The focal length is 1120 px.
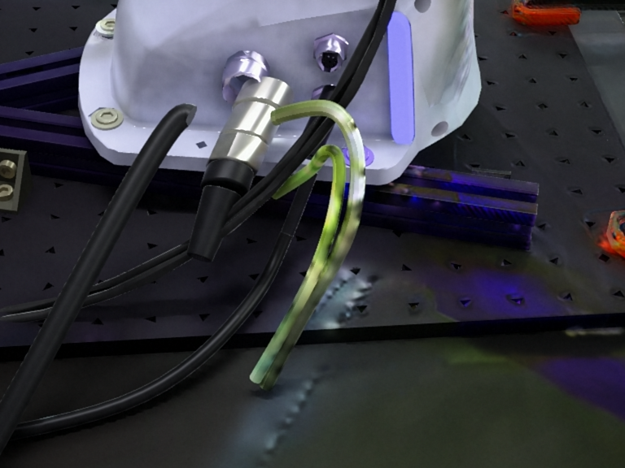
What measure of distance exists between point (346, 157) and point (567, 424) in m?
0.168

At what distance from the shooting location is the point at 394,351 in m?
0.536

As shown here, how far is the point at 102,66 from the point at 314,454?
0.836 ft

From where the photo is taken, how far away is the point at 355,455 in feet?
1.613

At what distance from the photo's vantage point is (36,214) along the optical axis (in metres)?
0.583

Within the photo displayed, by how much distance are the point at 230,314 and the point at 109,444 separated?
0.283 ft

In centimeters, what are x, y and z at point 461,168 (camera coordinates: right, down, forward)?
(8.2, -3.6, 61.9)

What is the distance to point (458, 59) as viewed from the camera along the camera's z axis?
581 millimetres

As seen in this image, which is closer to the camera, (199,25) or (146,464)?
(146,464)

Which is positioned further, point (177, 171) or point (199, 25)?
point (177, 171)

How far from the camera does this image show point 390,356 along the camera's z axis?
1.750 ft

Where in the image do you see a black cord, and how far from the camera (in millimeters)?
[209,344], 513 millimeters

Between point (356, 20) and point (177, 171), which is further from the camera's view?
point (177, 171)

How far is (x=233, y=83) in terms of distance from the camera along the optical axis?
0.549 metres

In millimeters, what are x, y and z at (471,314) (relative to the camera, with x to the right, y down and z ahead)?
(77, 39, 540)

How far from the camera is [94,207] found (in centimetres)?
58.8

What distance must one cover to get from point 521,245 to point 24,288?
25.0 centimetres

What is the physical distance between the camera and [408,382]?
20.57 inches
